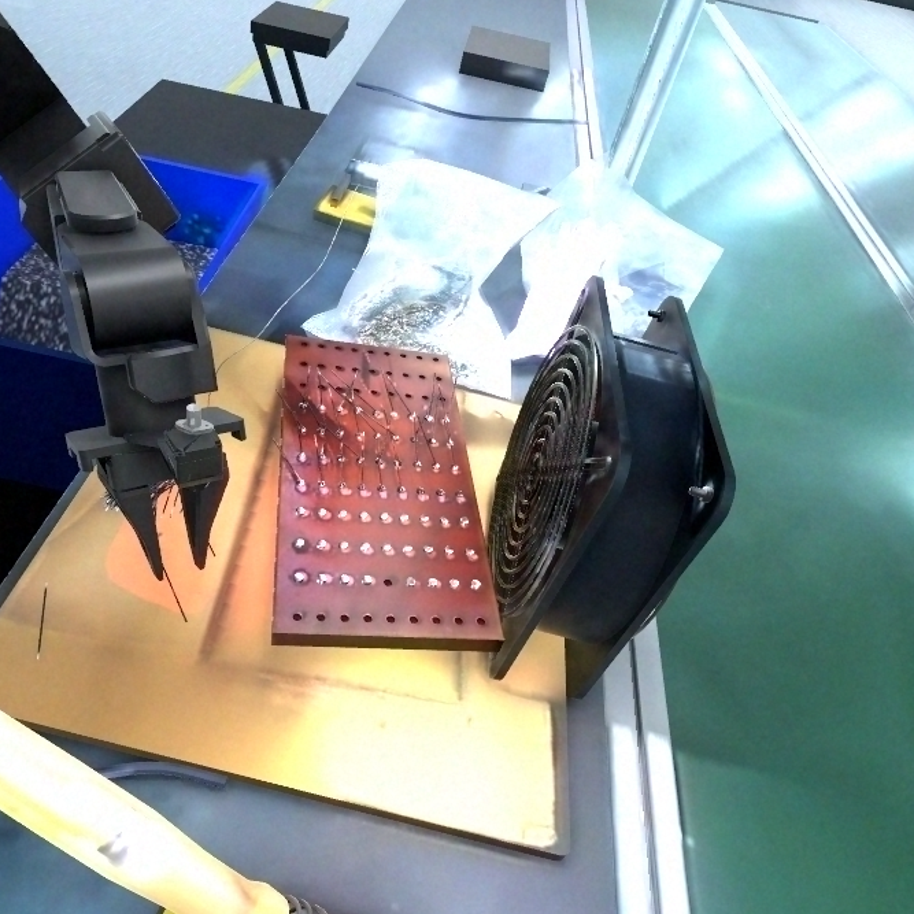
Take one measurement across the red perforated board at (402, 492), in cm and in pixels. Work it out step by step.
Physical span ≈ 14.9 cm
Edge pixels: (278, 492), (475, 493)
Span in pixels = sqrt((475 - 278)^2 + (493 - 492)^2) = 197 px
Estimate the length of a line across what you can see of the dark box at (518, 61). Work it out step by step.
Physical span ≈ 17.2 cm
Edge pixels: (464, 49), (549, 68)
Span in pixels = sqrt((549 - 464)^2 + (68 - 49)^2) = 87 px
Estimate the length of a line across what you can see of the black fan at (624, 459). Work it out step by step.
Physical span ≈ 23.3 cm
Edge pixels: (564, 637), (680, 298)
Span in pixels = sqrt((680 - 564)^2 + (637 - 298)^2) = 358 px
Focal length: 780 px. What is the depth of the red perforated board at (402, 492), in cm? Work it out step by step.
Depth = focal length * physical span / span in pixels = 780 * 14.9 / 197 = 59.0 cm
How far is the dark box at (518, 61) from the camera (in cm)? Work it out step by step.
Depth = focal length * physical span / span in pixels = 780 * 17.2 / 87 = 154.2 cm
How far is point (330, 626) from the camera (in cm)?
48.7
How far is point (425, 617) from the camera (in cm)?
50.3
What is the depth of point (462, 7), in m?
1.997
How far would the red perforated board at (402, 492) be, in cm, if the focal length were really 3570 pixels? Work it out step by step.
Depth = focal length * physical span / span in pixels = 3570 * 14.9 / 197 = 270.0 cm
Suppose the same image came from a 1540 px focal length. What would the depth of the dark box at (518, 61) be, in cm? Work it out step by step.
Depth = focal length * physical span / span in pixels = 1540 * 17.2 / 87 = 304.5 cm
